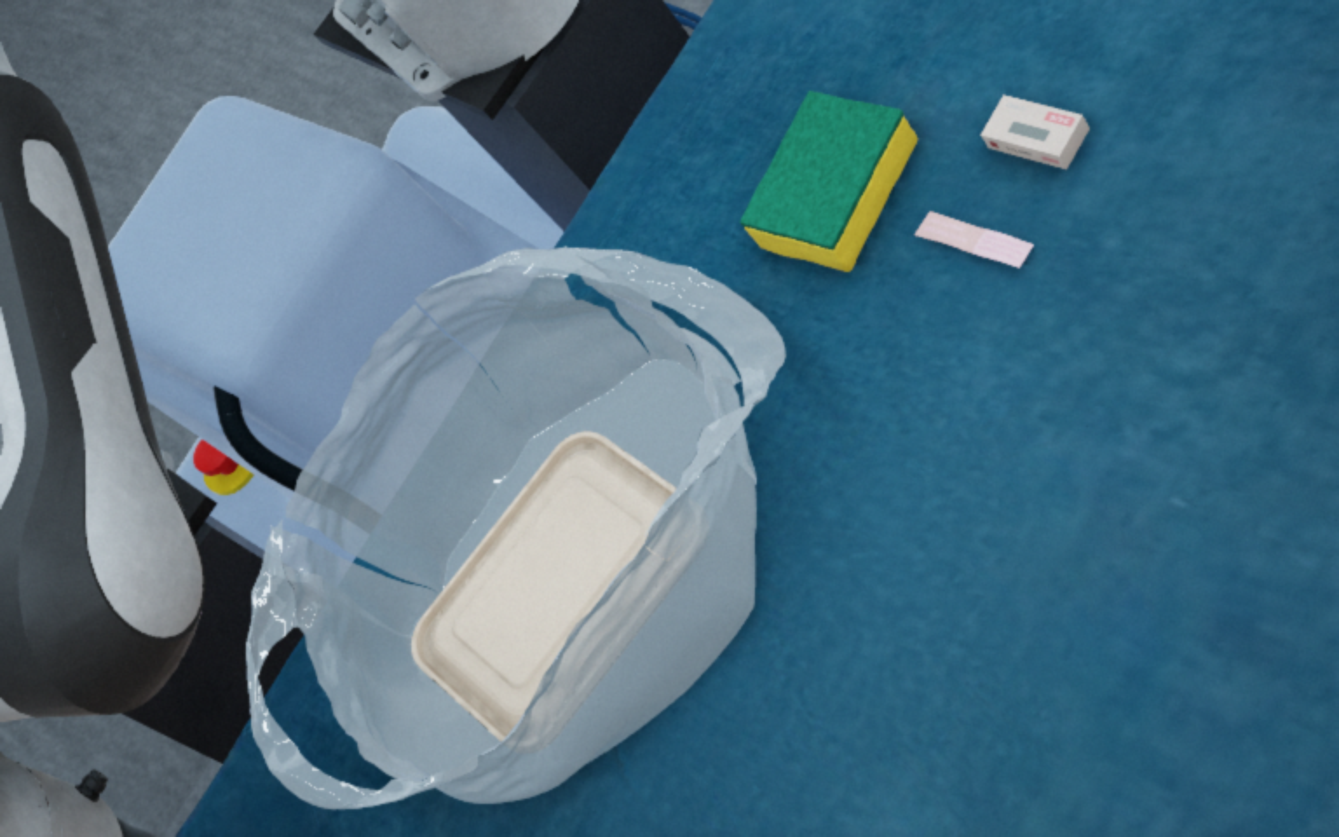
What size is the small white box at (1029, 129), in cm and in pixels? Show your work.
Physical size ≈ 5.7 cm
Endpoints: (990, 119), (1080, 144)
Apparent size = √((1080 − 990)² + (144 − 119)²) = 93 px
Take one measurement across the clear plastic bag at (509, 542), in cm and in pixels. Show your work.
Physical size ≈ 33.2 cm
Endpoints: (476, 803), (547, 249)
Apparent size = √((547 − 476)² + (803 − 249)²) = 559 px
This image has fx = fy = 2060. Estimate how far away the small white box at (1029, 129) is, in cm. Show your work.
Distance = focal length × physical size / apparent size = 2060 × 5.7 / 93 = 126.3 cm
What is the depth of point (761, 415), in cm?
123.5
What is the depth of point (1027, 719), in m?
1.07
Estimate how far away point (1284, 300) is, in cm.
111.1
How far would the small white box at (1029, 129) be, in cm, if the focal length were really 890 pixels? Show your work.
Distance = focal length × physical size / apparent size = 890 × 5.7 / 93 = 54.5 cm
